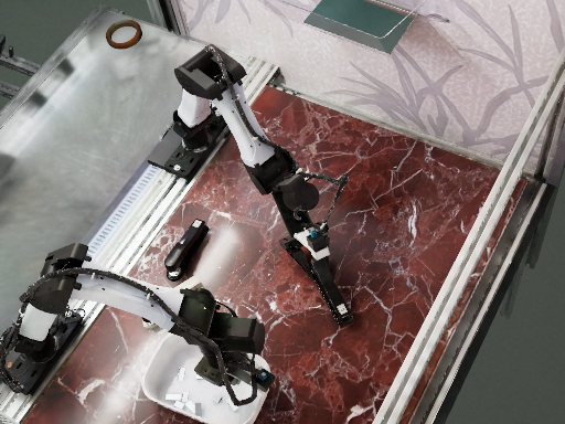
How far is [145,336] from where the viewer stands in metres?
1.750

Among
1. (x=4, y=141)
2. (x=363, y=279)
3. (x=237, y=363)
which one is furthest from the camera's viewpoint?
(x=4, y=141)

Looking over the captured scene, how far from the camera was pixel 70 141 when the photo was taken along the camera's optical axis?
6.806 ft

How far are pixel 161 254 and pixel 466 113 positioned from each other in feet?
2.551

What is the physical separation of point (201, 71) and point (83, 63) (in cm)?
73.2

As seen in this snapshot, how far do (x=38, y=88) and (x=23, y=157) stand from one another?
231 mm

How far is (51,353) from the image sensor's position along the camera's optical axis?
1709 mm

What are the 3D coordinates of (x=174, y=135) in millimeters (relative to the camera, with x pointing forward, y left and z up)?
(2025, 268, 191)

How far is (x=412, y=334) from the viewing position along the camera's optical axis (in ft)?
5.518

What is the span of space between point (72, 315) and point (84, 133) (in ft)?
1.760

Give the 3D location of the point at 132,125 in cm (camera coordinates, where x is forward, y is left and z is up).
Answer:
(208.1, 38.3, 22.2)

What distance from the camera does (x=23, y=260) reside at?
1.891 meters

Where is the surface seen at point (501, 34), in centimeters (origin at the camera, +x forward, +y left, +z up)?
(165.1, -44.5, 36.0)

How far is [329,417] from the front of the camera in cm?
160.5

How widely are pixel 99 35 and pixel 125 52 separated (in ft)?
0.357

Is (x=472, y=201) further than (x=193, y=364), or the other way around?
(x=472, y=201)

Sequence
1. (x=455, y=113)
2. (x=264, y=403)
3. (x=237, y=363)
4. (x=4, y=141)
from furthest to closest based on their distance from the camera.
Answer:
(x=4, y=141) > (x=455, y=113) > (x=264, y=403) > (x=237, y=363)

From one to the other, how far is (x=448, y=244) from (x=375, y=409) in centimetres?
40.9

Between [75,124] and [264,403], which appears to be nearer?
[264,403]

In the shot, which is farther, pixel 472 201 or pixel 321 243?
pixel 472 201

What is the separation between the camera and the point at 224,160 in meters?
1.988

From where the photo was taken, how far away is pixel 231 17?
2080mm

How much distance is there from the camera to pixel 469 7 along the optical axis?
163.8 centimetres
